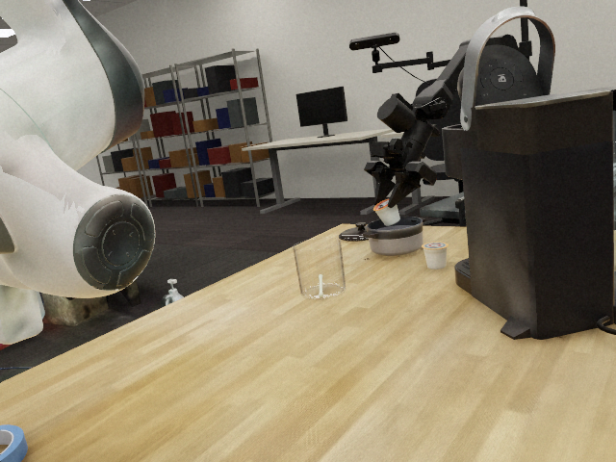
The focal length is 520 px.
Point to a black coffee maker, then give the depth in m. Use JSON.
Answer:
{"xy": [551, 279], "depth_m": 0.659}

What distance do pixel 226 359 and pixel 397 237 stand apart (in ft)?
1.627

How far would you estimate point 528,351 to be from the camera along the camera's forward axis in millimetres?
656

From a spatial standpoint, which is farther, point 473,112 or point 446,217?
point 446,217

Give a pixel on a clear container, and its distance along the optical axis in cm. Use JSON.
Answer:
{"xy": [314, 253], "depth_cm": 91.0}

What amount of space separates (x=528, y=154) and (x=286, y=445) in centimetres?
43.3

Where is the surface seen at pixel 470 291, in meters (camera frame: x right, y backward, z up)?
(0.266, -0.856, -0.099)

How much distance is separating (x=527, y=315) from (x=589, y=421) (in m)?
0.190

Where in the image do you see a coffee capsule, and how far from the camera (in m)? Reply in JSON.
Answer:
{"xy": [388, 213], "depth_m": 1.131}

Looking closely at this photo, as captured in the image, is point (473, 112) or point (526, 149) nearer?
point (526, 149)

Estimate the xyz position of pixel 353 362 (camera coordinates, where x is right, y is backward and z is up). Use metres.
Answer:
(0.061, -0.694, -0.175)

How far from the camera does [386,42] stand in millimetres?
1799

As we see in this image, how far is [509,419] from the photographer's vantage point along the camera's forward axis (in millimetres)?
531

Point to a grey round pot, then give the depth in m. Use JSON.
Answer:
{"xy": [406, 232], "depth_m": 1.104}

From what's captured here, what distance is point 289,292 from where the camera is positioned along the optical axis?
39.36 inches

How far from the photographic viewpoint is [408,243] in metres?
1.112

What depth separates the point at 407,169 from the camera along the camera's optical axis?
3.538 feet

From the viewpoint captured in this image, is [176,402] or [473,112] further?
[473,112]

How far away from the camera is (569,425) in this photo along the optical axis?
508 millimetres

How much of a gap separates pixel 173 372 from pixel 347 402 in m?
0.272

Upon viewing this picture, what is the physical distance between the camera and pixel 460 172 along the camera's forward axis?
31.85 inches
